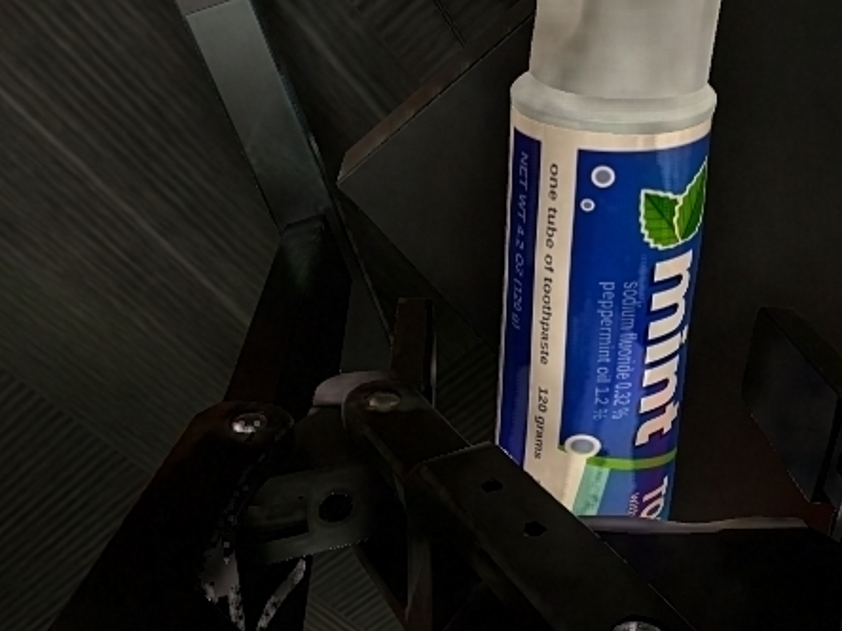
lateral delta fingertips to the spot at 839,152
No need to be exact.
5 centimeters right.
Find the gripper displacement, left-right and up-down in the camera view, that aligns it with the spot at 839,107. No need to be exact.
5 centimeters right; 4 centimeters up.
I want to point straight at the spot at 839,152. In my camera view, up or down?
Up.
